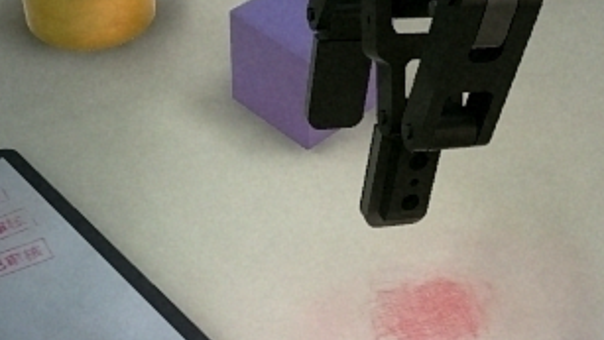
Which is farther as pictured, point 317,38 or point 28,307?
point 28,307

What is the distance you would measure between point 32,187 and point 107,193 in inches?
1.61

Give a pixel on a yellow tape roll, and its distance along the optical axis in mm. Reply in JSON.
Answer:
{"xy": [73, 0], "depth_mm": 646}

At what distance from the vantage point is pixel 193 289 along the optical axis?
0.531 m

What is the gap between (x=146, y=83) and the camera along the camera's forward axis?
2.135ft

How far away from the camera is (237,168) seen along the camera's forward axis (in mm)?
597

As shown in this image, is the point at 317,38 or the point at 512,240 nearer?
the point at 317,38

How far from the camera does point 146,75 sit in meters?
0.656

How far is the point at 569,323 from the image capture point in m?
0.520

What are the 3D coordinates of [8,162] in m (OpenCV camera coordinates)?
(-0.167, -0.005, 0.592)

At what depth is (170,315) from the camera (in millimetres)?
515

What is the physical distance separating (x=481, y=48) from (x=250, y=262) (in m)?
0.282

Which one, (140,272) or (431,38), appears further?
(140,272)

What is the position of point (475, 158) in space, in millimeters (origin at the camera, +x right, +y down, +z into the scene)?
(101, -7, 606)

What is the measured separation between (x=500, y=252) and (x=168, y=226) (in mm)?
179

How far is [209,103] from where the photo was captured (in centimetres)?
63.8

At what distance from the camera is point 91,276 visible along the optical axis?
1.741 feet

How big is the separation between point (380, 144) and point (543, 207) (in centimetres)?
27.6
